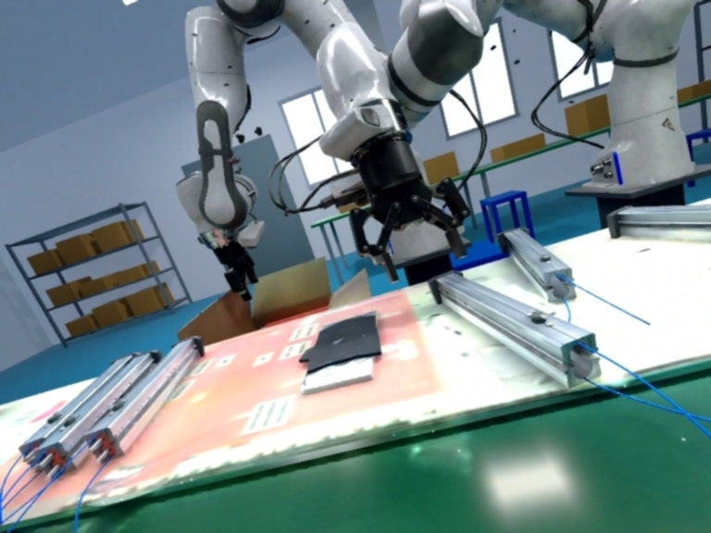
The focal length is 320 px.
Input: Is the silver metal bar at <553, 355> nearer to the camera than the flat rectangular slab at <333, 377>, or the other way round? Tell me briefly.
Output: Pretty sure it's the silver metal bar.
Input: I wonder if the spot at <451, 19> is further away from the camera than the spot at <296, 278>.
Output: No.
Input: Distance from the silver metal bar at <553, 355> to the flat rectangular slab at <333, 377>? Answer in centimetres. Tell me briefly.
Output: roughly 21.0 centimeters
Input: Along the viewing direction, how far away is the spot at <278, 487>? Answer in centimetres. Tell me briefly.
Output: It's about 24.8 centimeters away.
Input: From where the camera is, is the spot at <344, 152> the more distant one compared to the spot at <633, 468>?
Output: Yes.
